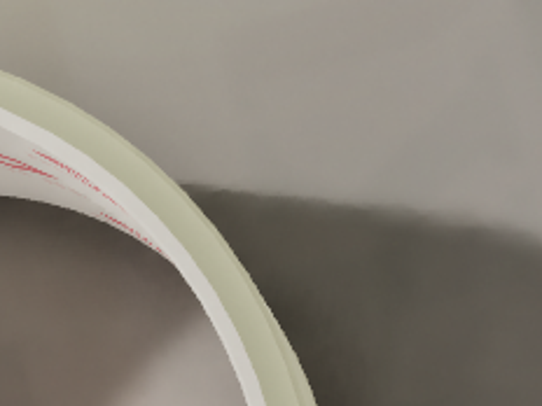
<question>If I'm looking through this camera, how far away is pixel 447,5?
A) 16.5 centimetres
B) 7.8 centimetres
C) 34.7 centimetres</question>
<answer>A</answer>
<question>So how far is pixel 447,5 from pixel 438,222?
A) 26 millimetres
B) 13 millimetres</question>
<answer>A</answer>
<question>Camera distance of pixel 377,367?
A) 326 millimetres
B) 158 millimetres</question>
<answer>B</answer>
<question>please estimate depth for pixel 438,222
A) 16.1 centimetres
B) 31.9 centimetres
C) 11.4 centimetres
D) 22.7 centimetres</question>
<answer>A</answer>
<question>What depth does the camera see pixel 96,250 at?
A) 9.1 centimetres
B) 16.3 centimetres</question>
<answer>B</answer>
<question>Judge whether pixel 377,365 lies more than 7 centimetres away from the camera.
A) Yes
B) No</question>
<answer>A</answer>
